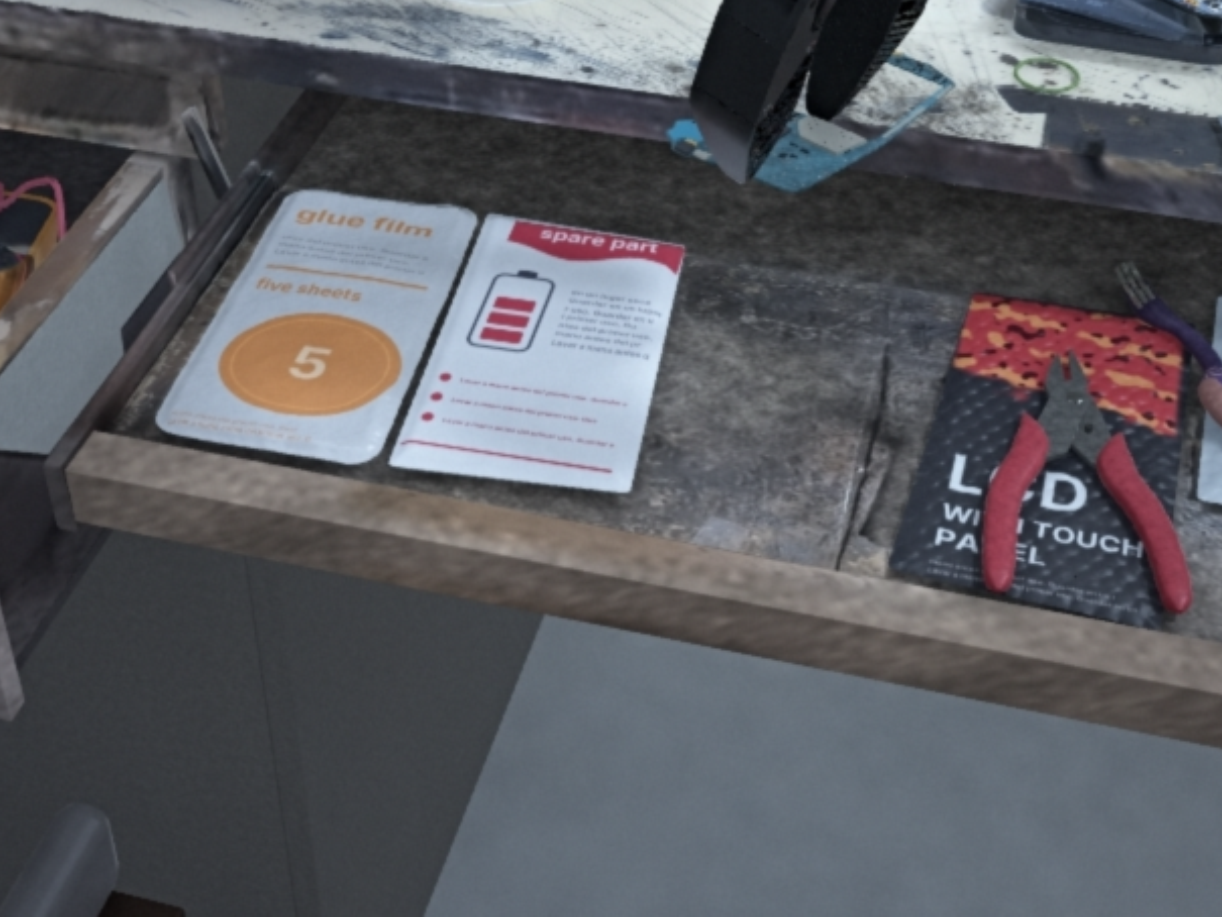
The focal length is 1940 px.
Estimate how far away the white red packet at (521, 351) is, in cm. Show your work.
Physical span: about 9.1 cm
Edges: (440, 333), (654, 381)
Apparent span = sqrt((654 - 440)^2 + (381 - 333)^2) = 219 px
Depth = focal length * physical span / apparent span = 1940 * 9.1 / 219 = 80.6 cm
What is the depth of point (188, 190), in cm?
90.9
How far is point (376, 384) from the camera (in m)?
0.76
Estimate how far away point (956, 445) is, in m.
0.74
